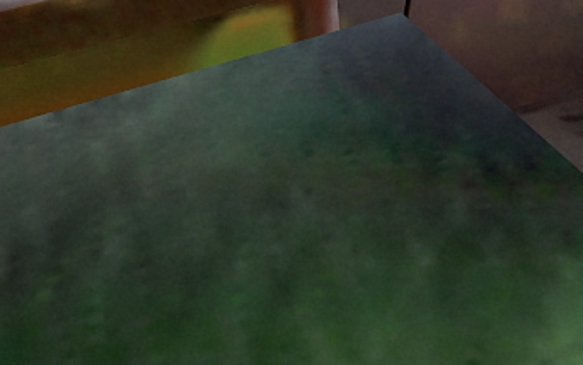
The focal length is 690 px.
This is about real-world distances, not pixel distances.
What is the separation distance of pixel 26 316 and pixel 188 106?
0.060m

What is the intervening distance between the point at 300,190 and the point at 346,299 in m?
0.027

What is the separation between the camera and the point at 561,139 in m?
0.449

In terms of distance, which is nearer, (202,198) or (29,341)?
(29,341)

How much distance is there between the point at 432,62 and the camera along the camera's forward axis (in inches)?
6.01

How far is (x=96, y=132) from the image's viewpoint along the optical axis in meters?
0.149

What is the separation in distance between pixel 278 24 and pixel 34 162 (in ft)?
0.269

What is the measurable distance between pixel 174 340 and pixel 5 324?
0.094ft

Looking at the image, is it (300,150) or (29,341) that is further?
(300,150)

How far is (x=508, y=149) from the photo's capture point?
0.126m

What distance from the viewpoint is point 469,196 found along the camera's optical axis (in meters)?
0.117

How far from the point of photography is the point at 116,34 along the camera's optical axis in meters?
0.180

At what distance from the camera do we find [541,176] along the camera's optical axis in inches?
4.68

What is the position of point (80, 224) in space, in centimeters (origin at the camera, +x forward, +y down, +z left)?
(12.6, 0.8, 3.8)

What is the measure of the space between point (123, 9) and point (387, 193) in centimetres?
9.4

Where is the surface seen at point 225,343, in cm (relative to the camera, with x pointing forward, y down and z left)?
(10.0, 2.3, 1.0)

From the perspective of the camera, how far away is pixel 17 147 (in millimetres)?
149

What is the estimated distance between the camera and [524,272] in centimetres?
10.3

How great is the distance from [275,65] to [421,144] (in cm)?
4.6

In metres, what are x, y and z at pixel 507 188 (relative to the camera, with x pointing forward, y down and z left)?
(0.118, 0.001, -0.037)
